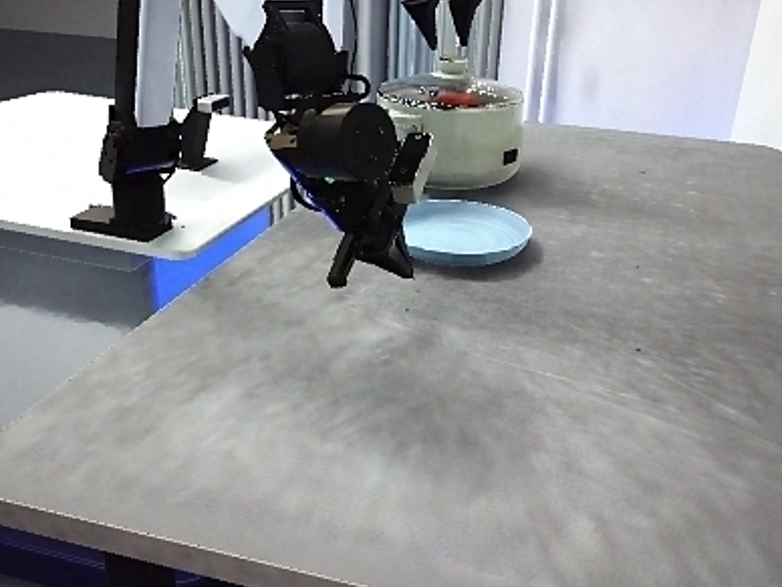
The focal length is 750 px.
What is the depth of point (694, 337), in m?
0.770
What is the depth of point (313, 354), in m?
0.706
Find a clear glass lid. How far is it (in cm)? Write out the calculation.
Location: (436, 91)
Opposite edges: (380, 82), (505, 82)
Size in pixels = 505 − 380 = 125 px
True size ≈ 20.2 cm
Depth = focal length × true size / size in pixels = 750 × 20.2 / 125 = 121.2 cm
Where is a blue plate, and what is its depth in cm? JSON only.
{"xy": [484, 228], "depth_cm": 102.2}
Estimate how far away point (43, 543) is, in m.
1.307
